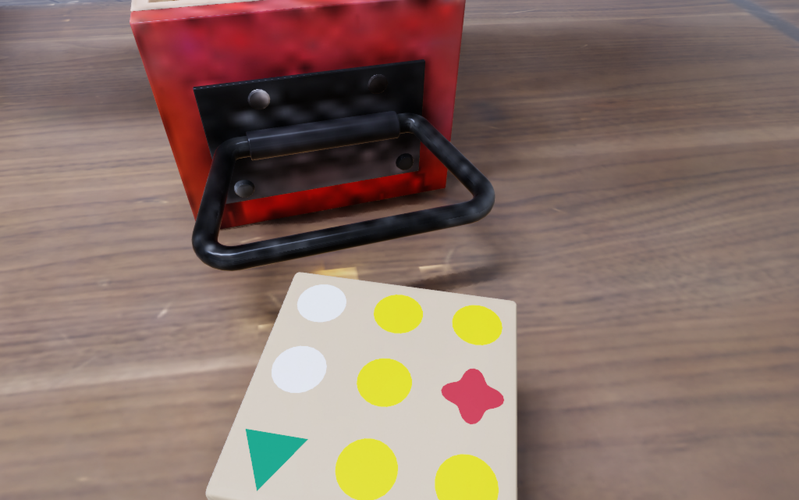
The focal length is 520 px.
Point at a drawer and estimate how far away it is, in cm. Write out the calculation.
Location: (273, 70)
Endpoints: (167, 138), (455, 94)
Apparent size = sqrt((455 - 167)^2 + (138 - 94)^2) = 291 px
True size: about 11.3 cm
Distance from the camera = focal length * true size / apparent size = 520 * 11.3 / 291 = 20.2 cm
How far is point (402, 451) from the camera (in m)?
0.100
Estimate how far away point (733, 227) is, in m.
0.235
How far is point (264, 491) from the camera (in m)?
0.094
